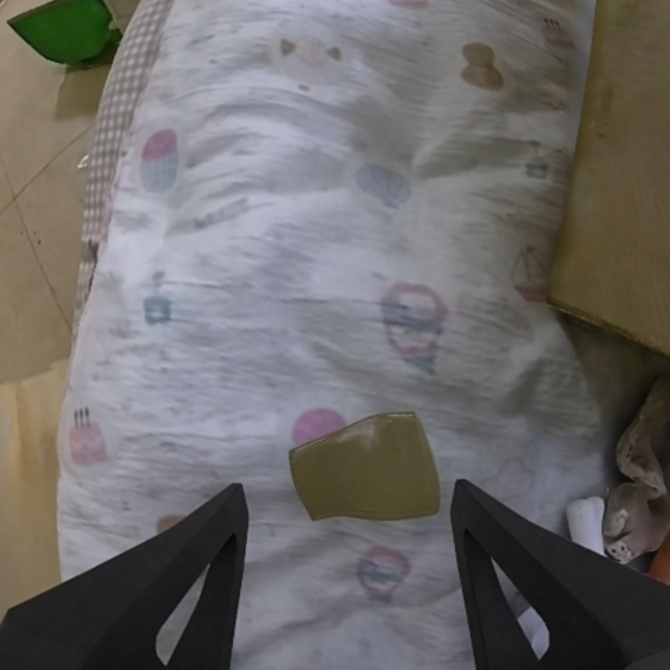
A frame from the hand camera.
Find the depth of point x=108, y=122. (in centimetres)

approximately 18.6 centimetres

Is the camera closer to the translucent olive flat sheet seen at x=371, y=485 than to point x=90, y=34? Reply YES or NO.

YES

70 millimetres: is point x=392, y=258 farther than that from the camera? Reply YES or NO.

YES

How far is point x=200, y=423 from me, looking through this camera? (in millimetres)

approximately 127 millimetres

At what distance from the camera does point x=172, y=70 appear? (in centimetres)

approximately 14.6 centimetres

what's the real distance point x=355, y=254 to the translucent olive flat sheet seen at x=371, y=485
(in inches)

approximately 3.0 inches

